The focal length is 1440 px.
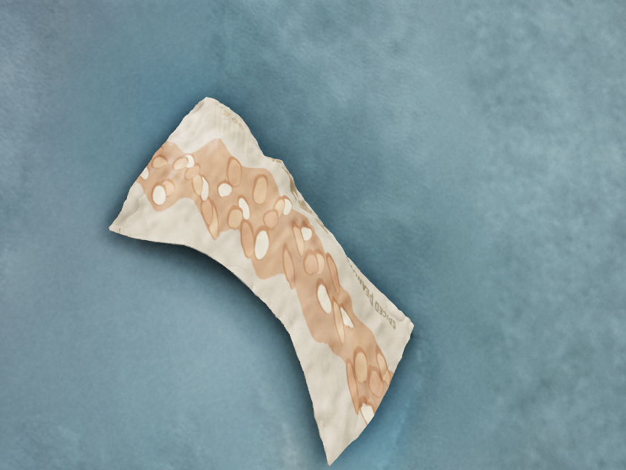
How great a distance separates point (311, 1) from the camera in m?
0.864

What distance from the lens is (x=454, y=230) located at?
0.835 metres

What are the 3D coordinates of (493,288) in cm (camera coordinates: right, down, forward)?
(10.4, 3.1, 82.9)

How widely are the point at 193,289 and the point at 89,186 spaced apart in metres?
0.079

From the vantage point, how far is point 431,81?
867mm

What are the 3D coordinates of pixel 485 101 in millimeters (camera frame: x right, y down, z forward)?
(104, -81, 873)

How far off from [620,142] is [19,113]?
0.365 metres

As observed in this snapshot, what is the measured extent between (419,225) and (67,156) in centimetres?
20.3

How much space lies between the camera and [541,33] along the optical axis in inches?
35.52

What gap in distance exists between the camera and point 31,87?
79.4 centimetres

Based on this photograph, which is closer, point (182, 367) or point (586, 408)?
point (182, 367)

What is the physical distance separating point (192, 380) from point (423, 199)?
0.178m

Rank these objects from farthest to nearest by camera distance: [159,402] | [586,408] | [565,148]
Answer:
[565,148] → [586,408] → [159,402]

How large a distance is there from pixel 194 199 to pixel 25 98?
0.360 feet

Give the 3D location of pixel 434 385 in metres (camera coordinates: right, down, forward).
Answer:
(0.067, 0.083, 0.797)

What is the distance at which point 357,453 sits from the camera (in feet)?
2.528

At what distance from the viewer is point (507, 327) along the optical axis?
82.2 centimetres

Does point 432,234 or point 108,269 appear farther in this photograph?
point 432,234

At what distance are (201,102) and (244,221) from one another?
0.263 ft

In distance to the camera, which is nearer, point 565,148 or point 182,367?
point 182,367

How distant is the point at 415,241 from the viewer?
0.826m

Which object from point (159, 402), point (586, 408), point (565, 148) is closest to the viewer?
point (159, 402)

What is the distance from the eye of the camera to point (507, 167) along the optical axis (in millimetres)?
860
